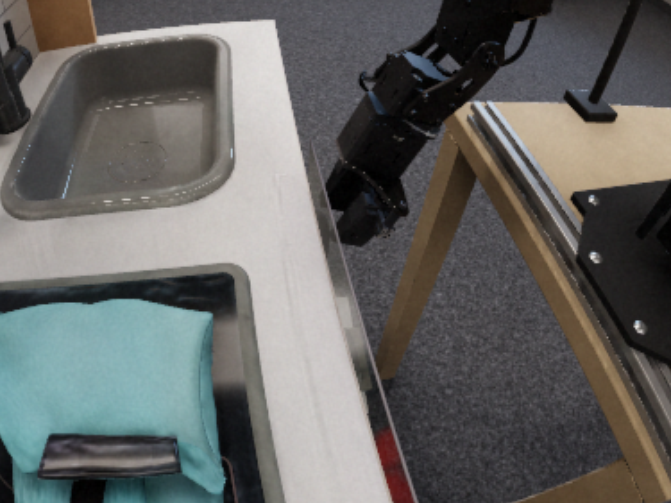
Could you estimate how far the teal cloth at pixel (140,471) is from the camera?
Its depth is about 5.8 inches.
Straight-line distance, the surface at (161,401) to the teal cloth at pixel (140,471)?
1.3 inches
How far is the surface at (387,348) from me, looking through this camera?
About 26.2 inches.
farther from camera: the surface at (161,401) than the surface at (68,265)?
no
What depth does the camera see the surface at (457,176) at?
I'd say 15.2 inches.
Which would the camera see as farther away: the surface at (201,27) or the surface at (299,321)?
The surface at (201,27) is the more distant one.
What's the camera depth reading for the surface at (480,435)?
Roughly 27.6 inches from the viewpoint.
